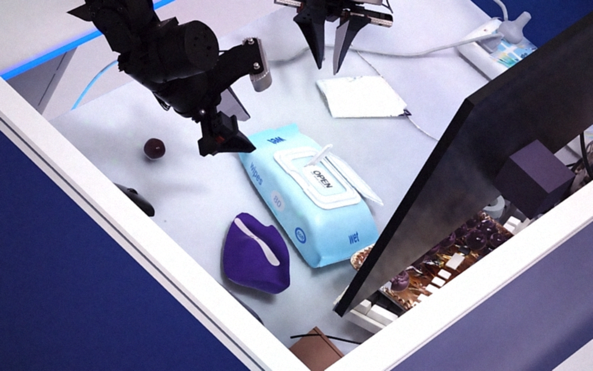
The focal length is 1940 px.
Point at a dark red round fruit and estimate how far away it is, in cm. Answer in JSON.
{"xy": [155, 152], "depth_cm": 250.6}
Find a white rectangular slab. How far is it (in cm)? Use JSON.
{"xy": [373, 100], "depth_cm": 274.4}
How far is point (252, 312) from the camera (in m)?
2.26
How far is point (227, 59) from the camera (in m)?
2.37
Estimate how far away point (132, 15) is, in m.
2.29
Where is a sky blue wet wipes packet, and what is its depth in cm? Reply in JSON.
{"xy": [316, 214], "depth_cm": 247.4}
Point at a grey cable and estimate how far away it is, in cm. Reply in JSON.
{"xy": [431, 50], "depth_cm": 285.3}
